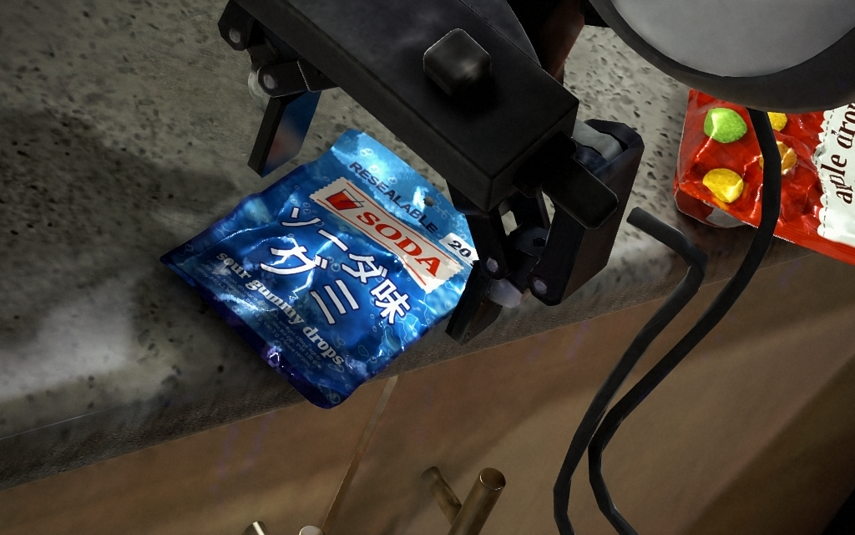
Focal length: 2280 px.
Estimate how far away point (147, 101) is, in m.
0.835
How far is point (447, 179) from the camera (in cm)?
60.9
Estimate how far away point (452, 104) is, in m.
0.600
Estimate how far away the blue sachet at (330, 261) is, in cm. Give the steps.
Real span ≈ 7.8 cm
Edge pixels: (269, 185), (403, 351)
Span in pixels = √((403 − 269)² + (351 − 185)²) = 213 px
Depth = focal length × real span ÷ span in pixels = 2280 × 7.8 ÷ 213 = 83.5 cm
